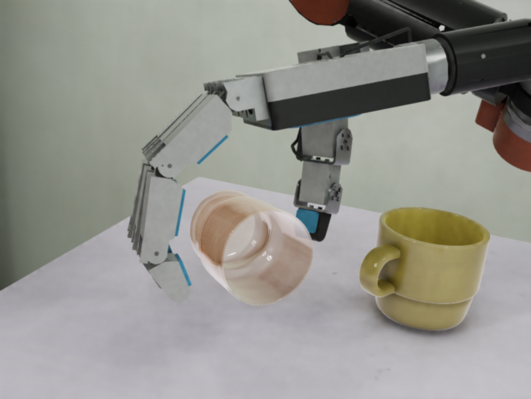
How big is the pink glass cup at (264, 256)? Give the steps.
Physical size ≈ 11.0 cm
Opposite edges: (191, 219), (305, 277)
Apparent size = sqrt((305 - 191)^2 + (277 - 219)^2) = 128 px
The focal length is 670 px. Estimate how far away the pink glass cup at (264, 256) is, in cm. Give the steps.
Depth = focal length * physical size / apparent size = 670 * 11.0 / 128 = 57.6 cm
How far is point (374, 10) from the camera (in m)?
0.600
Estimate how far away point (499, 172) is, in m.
1.072
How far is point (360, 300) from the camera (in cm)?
55.8
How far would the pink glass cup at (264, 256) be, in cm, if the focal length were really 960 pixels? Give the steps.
Depth = focal length * physical size / apparent size = 960 * 11.0 / 128 = 82.5 cm
